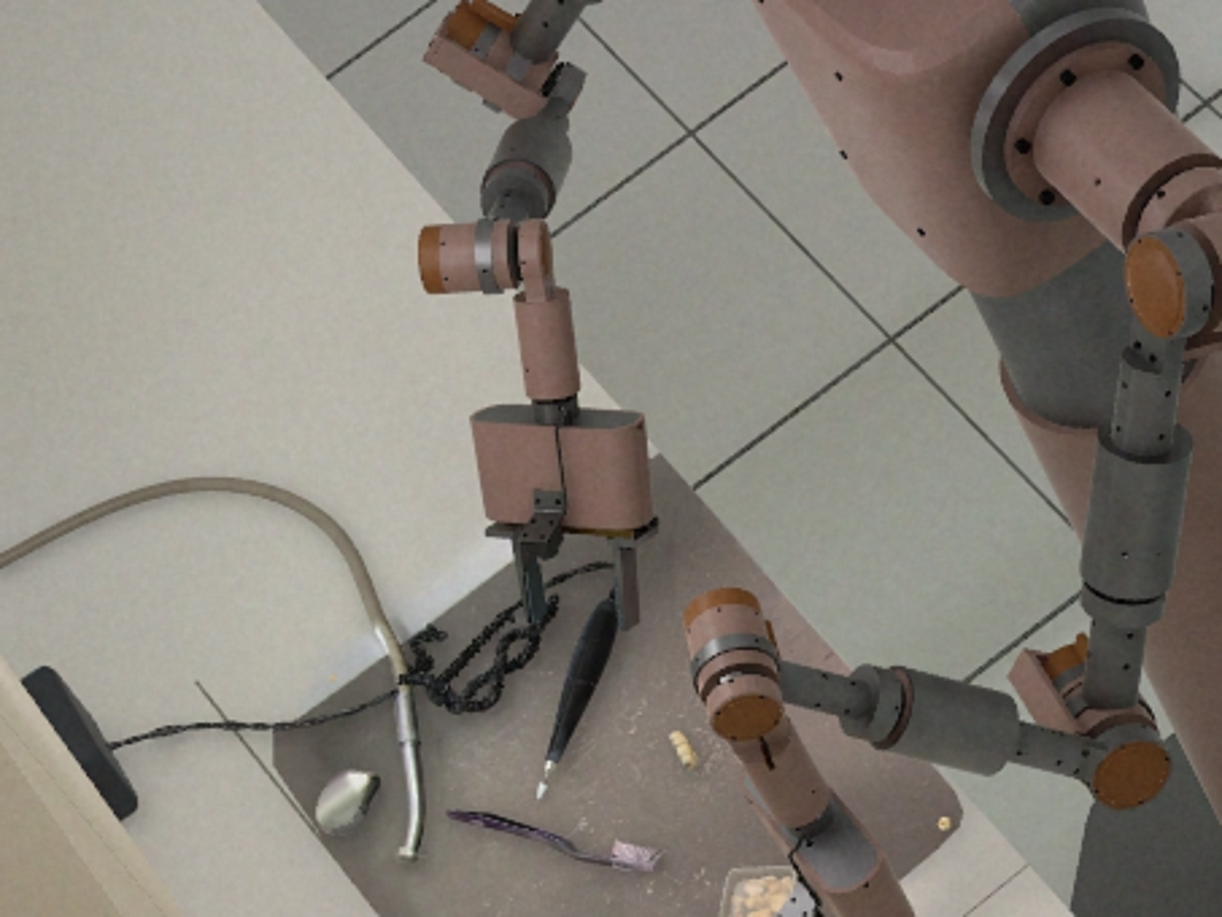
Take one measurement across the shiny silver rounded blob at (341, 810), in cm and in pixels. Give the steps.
Real size ~ 5.4 cm
Endpoints: (331, 833), (359, 771)
Apparent size = sqrt((359 - 331)**2 + (833 - 771)**2) = 68 px
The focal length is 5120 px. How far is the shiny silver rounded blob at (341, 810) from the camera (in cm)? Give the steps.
Distance = focal length * real size / apparent size = 5120 * 5.4 / 68 = 406.6 cm
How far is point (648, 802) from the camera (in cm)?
396.1
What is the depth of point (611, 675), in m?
4.05
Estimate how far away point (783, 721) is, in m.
3.41
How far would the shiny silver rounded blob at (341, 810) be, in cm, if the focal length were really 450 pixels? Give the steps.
Distance = focal length * real size / apparent size = 450 * 5.4 / 68 = 35.7 cm
